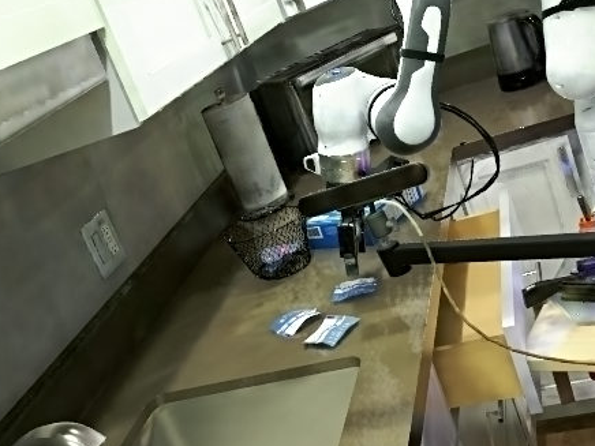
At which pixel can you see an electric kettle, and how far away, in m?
(523, 51), 2.305 m

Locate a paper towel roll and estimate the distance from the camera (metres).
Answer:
(236,142), 2.070 metres

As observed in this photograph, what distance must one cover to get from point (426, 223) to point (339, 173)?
1.245 feet

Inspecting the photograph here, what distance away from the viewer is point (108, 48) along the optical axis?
1247 mm

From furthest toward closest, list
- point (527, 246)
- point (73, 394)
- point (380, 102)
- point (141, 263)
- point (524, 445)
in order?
point (524, 445) → point (141, 263) → point (73, 394) → point (380, 102) → point (527, 246)

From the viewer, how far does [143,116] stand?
127.9cm

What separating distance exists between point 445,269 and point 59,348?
2.868 feet

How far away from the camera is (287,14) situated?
210.1cm

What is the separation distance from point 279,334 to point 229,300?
0.257 m

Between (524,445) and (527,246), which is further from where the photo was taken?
(524,445)

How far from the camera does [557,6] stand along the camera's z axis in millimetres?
1297

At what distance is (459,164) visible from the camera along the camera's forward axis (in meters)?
2.116

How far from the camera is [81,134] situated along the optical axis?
131.5cm

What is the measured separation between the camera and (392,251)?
1.085 metres

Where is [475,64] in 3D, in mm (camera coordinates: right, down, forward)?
(561, -501, 2613)

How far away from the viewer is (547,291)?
1.416 m

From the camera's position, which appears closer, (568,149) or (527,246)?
(527,246)

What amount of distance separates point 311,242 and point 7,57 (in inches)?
35.28

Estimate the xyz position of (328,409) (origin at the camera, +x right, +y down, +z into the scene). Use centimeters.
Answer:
(4.9, 30.2, 133.3)
